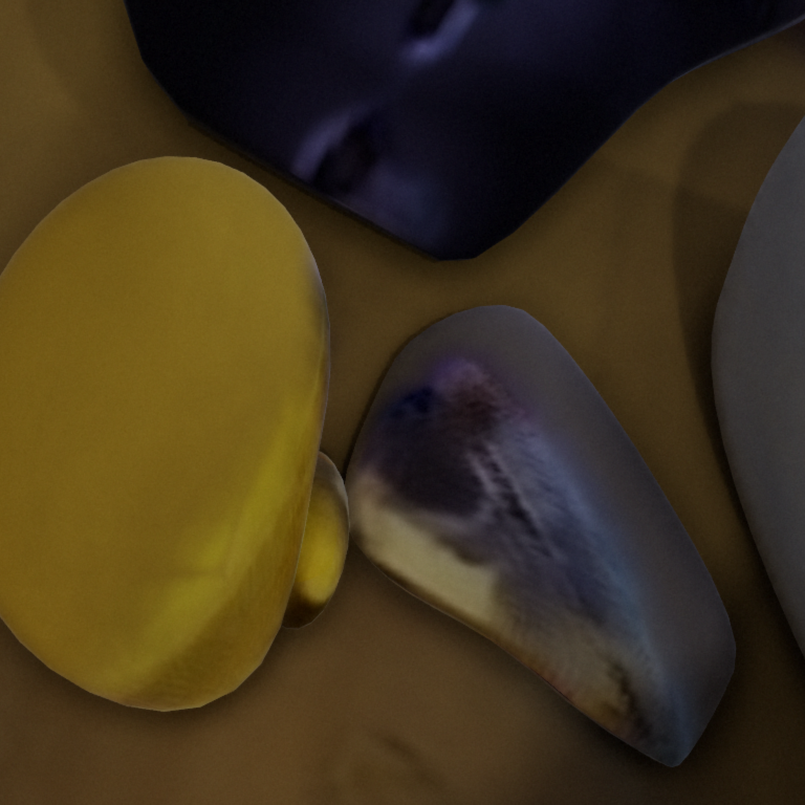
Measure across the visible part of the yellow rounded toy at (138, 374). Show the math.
Physical size ≈ 12.7 cm
Edges: (117, 167), (172, 710)
Size in pixels = √((172 - 117)² + (710 - 167)²) = 546 px
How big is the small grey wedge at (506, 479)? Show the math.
Physical size ≈ 10.7 cm
Edges: (378, 390), (734, 638)
Size in pixels = √((734 - 378)² + (638 - 390)²) = 434 px
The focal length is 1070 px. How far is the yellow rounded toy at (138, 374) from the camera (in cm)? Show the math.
Distance = focal length × physical size / size in pixels = 1070 × 12.7 / 546 = 24.9 cm
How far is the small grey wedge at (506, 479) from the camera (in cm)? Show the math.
Distance = focal length × physical size / size in pixels = 1070 × 10.7 / 434 = 26.4 cm
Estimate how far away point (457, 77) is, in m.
0.301
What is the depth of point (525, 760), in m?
0.262
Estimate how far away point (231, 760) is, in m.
0.253
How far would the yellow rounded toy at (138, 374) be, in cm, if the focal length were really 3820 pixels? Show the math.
Distance = focal length × physical size / size in pixels = 3820 × 12.7 / 546 = 88.9 cm
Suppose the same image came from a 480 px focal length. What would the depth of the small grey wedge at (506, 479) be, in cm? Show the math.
Distance = focal length × physical size / size in pixels = 480 × 10.7 / 434 = 11.8 cm
